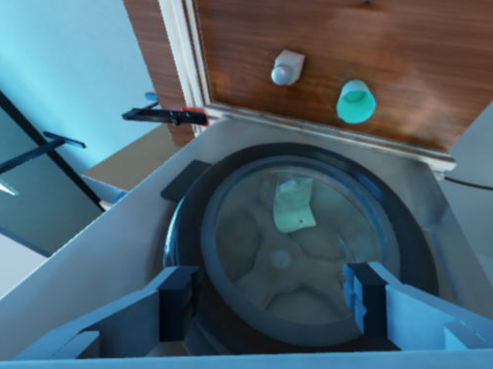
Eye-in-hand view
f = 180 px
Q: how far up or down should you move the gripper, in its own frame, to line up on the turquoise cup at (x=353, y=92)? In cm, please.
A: 17.2 up
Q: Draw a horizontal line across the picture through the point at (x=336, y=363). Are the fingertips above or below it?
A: Above.
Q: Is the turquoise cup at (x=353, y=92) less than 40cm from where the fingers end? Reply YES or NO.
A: YES.
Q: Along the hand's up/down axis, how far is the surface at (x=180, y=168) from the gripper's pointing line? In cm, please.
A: 4.7 up
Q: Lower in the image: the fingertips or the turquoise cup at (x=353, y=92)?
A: The fingertips.
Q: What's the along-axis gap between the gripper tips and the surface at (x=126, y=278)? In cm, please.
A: 6.8
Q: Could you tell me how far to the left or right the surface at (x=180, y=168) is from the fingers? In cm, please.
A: 12.5 left
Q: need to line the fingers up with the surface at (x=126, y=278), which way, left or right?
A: left
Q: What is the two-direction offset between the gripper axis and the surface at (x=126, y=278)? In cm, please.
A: 11.9 left, 4.1 down
